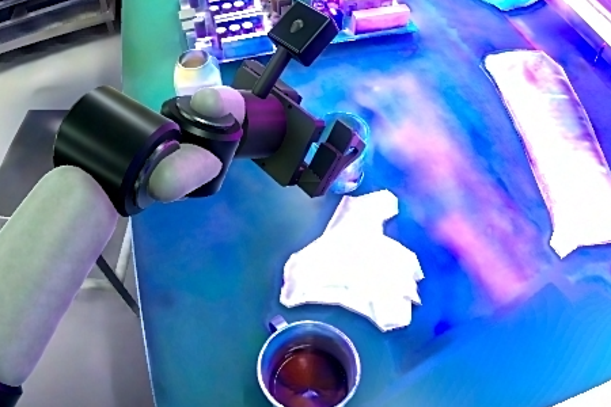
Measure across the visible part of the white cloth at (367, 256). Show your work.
Real size ~ 11.8 cm
Opposite edges: (312, 242), (422, 270)
Size in the image = sqrt((422 - 312)**2 + (270 - 242)**2) = 114 px
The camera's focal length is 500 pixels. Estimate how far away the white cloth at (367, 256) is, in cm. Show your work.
Depth = focal length * real size / size in the image = 500 * 11.8 / 114 = 51.8 cm
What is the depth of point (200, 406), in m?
0.43
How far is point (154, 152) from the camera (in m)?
0.27
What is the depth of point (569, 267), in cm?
51.2
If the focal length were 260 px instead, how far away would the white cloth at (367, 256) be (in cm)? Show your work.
Depth = focal length * real size / size in the image = 260 * 11.8 / 114 = 26.9 cm
